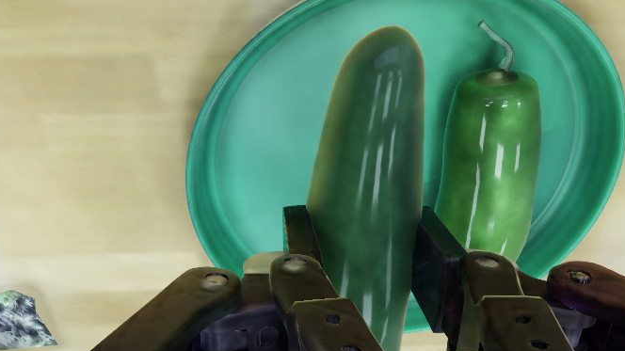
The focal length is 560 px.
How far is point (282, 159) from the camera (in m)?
0.253
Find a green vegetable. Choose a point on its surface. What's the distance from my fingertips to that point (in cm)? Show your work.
Where the fingertips would meet: at (357, 233), depth ≈ 17.3 cm
Green vegetable: at (502, 155), depth ≈ 21.3 cm
Forward = object depth − fingertip depth = 21.3 − 17.3 = 4.0 cm
Right of the fingertips ≈ 6.1 cm
Down from the fingertips ≈ -2.9 cm
Straight-line distance = √(forward² + right² + down²) = √(4.0² + 6.1² + (-2.9)²) = 7.8 cm
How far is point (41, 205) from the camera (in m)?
0.269
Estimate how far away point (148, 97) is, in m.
0.237
